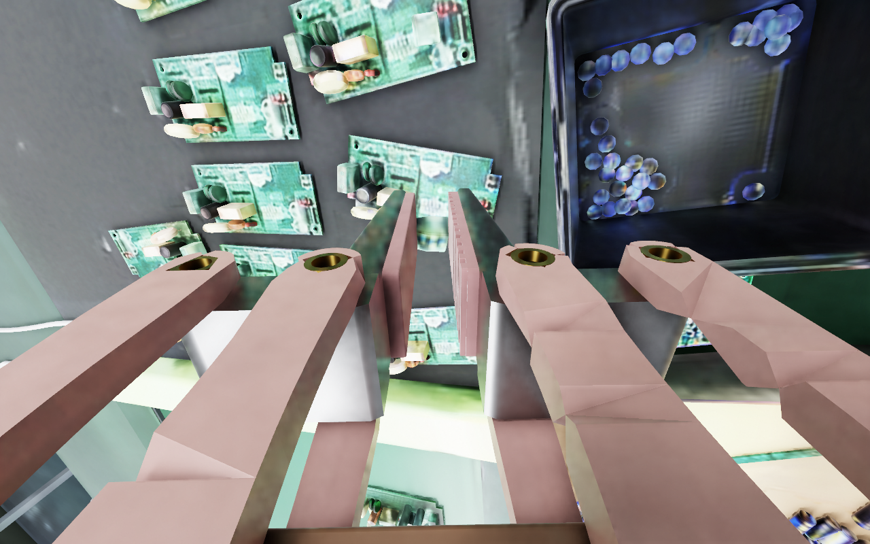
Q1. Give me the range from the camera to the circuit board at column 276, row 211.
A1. 21.6 cm

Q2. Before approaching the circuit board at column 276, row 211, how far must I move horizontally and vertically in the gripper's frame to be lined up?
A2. 10.2 cm to the left, then 2.8 cm down

